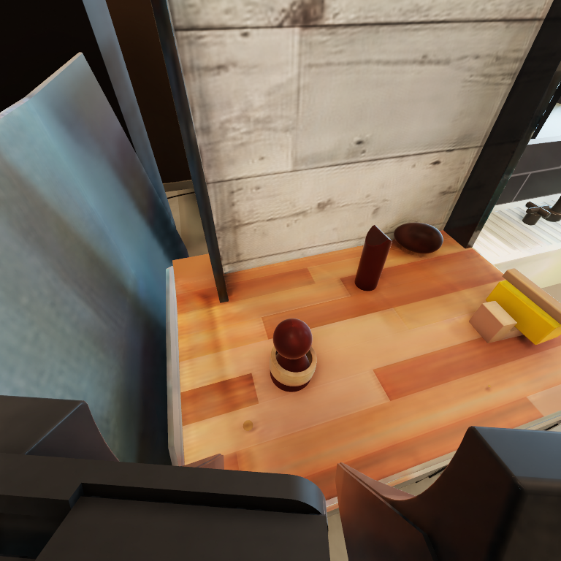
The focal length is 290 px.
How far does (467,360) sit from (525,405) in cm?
5.1

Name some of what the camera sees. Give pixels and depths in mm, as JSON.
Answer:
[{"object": "dark brown egg", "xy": [403, 234], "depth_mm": 370}, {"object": "wooden bar", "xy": [551, 310], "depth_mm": 254}, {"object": "small beige wooden block", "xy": [489, 317], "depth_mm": 279}, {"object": "dark red cylinder", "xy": [378, 239], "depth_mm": 291}, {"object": "cream wooden ring", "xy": [283, 376], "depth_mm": 236}, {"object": "dark red pawn", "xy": [289, 330], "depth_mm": 213}]

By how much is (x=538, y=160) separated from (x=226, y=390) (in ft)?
1.781

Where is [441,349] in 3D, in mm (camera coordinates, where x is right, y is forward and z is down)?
(159, 282, 68)

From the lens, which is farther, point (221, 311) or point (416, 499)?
point (221, 311)

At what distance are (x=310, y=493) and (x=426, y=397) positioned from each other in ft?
0.851

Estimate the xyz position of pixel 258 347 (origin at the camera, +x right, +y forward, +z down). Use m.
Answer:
(-0.022, 0.284, 0.066)

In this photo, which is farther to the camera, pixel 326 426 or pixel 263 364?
pixel 263 364

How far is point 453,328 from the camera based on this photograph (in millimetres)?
300

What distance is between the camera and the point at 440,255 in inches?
15.07

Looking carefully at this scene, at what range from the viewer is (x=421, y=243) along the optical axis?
36.0cm

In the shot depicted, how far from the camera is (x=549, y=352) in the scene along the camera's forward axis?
0.280 m

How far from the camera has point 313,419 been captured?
236 mm

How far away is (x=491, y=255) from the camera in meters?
0.384

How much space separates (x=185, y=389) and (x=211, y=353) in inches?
1.55

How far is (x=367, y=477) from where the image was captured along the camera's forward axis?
105mm

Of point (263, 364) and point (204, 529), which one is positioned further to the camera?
point (263, 364)

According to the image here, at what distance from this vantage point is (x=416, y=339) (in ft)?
0.954
